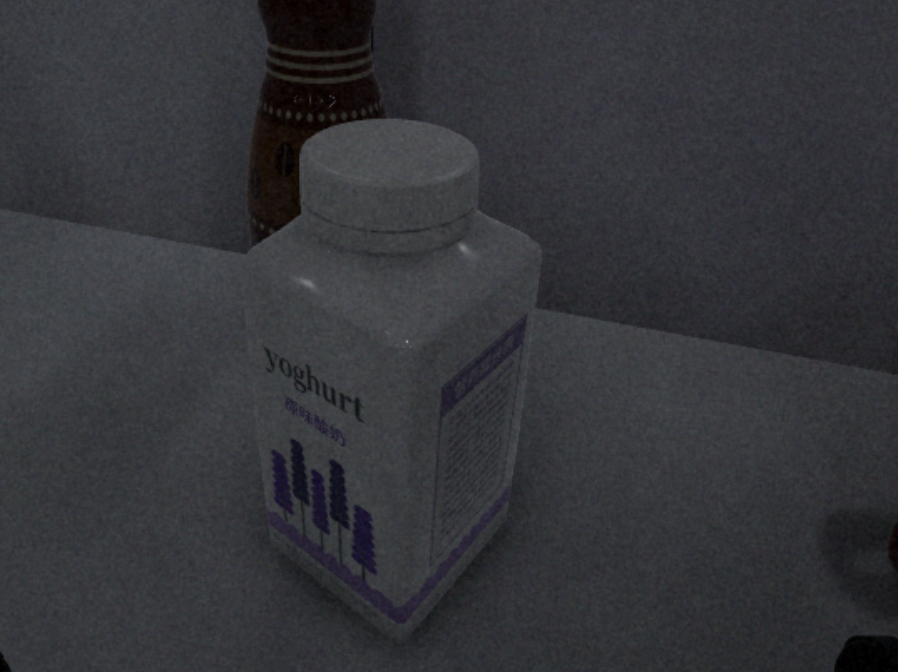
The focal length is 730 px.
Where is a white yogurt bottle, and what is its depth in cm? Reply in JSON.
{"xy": [338, 358], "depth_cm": 15.2}
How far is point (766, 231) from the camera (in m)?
0.285
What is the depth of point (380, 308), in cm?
14.3
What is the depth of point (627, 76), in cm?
27.3
